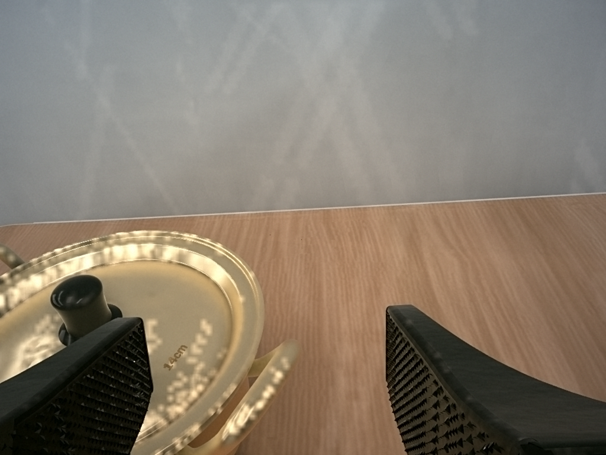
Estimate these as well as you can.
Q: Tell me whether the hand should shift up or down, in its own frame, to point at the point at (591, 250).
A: down
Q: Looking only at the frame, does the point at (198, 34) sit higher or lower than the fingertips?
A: higher
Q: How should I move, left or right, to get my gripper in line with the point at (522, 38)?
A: right
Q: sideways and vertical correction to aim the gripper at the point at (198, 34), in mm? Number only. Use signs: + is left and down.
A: [+65, -88]
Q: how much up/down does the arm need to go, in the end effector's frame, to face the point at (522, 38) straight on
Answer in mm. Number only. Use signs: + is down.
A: -84
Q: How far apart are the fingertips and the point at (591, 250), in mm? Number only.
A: 334
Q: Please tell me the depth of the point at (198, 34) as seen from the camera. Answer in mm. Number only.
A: 369
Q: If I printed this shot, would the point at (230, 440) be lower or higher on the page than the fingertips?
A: lower
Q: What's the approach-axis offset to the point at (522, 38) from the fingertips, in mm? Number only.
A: 280
